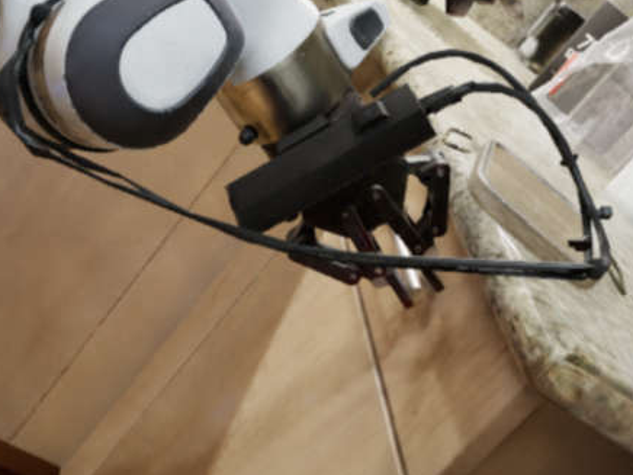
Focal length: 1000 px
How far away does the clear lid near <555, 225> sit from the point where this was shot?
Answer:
77.6 centimetres
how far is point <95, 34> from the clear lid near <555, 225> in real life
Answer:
39.3 centimetres
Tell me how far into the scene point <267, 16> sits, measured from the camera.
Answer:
61.4 centimetres
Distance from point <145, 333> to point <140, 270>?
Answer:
9.3 centimetres
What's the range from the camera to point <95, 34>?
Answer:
54.9 centimetres
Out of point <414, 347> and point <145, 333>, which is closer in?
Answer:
point <414, 347>
